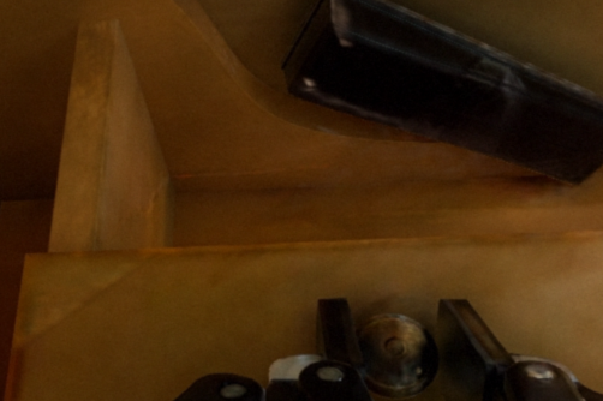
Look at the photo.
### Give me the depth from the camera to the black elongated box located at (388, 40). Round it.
12 in

